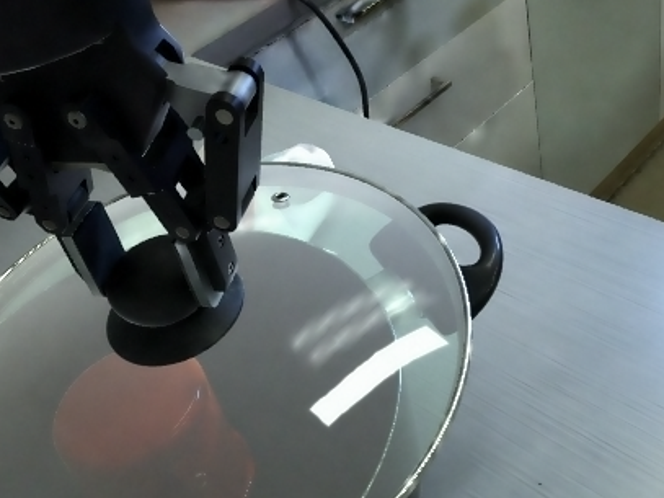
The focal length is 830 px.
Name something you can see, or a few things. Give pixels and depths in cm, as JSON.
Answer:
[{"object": "drawer", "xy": [398, 5], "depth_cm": 115.4}]

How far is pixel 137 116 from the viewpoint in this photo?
26.8cm

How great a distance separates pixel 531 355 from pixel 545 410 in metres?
0.040

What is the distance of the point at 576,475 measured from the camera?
17.32 inches

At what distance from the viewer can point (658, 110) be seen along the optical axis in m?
1.895

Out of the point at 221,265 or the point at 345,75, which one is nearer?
the point at 221,265

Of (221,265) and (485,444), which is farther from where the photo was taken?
(485,444)

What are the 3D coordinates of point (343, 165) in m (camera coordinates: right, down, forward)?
(0.010, -0.070, 0.689)

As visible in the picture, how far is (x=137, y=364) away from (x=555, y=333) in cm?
27.4

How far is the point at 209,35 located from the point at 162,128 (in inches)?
26.57

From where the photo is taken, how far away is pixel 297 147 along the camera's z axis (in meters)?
0.630

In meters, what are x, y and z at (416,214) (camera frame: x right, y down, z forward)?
(0.041, -0.017, 0.398)

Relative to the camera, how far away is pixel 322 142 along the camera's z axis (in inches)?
28.41

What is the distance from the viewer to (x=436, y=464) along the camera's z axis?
0.463 meters

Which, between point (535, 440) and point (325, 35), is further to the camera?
point (325, 35)

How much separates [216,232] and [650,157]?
1911 mm

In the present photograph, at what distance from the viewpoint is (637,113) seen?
1822 mm

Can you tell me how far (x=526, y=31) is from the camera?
140.2 cm
